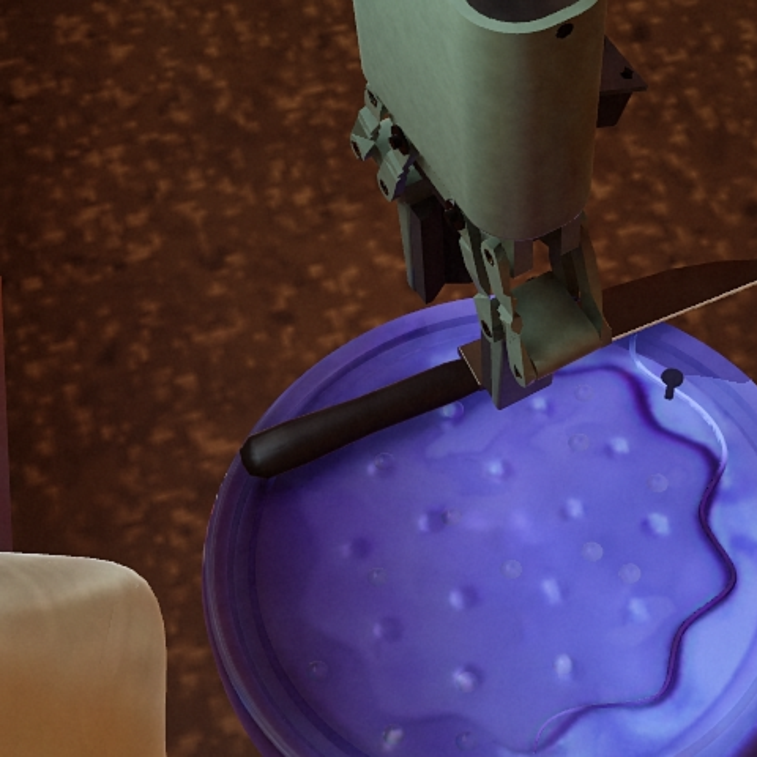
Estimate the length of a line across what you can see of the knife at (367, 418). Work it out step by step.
Actual span ≈ 1.5 cm
Edge pixels: (359, 397), (374, 433)
Span in the image = sqrt((374 - 359)^2 + (433 - 397)^2) = 39 px
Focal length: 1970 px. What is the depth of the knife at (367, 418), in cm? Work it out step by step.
Depth = focal length * actual span / span in the image = 1970 * 1.5 / 39 = 75.8 cm
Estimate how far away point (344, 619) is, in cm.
70.3
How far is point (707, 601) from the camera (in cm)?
70.4
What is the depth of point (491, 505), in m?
0.728
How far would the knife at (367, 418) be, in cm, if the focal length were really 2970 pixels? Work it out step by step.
Depth = focal length * actual span / span in the image = 2970 * 1.5 / 39 = 114.2 cm
